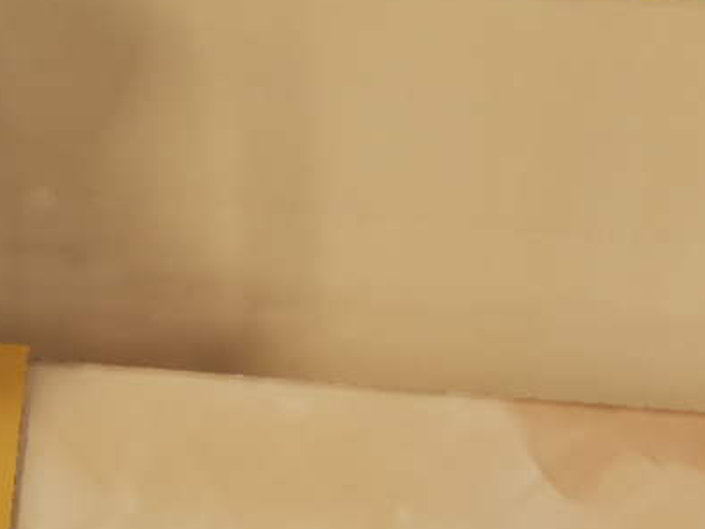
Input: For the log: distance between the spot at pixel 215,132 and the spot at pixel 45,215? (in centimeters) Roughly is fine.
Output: 6
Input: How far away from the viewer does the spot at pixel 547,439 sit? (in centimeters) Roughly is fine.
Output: 123
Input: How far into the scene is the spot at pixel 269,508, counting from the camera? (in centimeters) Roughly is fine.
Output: 123
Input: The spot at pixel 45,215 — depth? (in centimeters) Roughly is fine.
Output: 130
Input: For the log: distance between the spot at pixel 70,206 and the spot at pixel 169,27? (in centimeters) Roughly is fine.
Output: 7
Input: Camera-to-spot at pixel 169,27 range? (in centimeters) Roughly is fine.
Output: 131
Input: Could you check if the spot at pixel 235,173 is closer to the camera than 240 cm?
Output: yep
